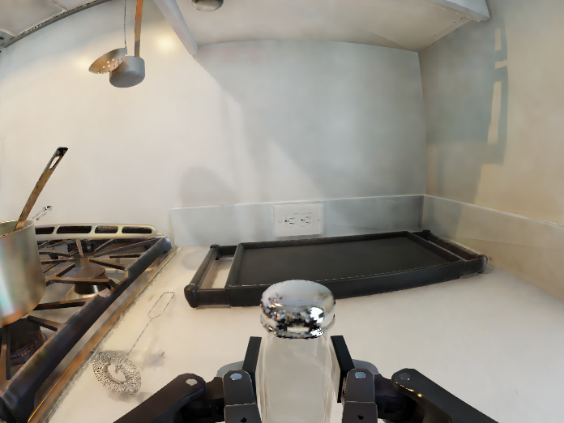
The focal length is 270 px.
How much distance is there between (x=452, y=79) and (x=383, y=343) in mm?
612

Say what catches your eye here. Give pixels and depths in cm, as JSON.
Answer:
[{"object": "black tray", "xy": [393, 267], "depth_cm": 41.2}, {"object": "small silver wire whisk", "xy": [125, 373], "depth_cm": 17.8}, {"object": "hanging skimmer ladle", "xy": [106, 57], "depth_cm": 32.2}]

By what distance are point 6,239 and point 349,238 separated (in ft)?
1.95

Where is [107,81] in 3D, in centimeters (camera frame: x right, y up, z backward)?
(-48.8, 35.9, -58.7)

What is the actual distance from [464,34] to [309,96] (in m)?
0.42

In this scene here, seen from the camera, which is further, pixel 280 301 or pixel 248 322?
pixel 248 322

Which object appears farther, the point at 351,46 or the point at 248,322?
the point at 351,46

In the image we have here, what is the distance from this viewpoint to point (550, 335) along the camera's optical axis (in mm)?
187

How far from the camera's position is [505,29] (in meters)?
0.31

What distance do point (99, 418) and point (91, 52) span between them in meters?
0.86

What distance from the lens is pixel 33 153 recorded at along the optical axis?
23.44 inches

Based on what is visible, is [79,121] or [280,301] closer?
[280,301]

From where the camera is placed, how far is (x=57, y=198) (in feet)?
2.06

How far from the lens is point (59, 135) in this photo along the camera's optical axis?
0.60m

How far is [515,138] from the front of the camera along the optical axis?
0.36 metres

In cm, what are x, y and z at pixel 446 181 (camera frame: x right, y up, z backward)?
(42.2, 7.5, -60.4)

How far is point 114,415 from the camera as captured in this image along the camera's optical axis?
0.519 feet

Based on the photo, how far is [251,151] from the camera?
25.79 inches
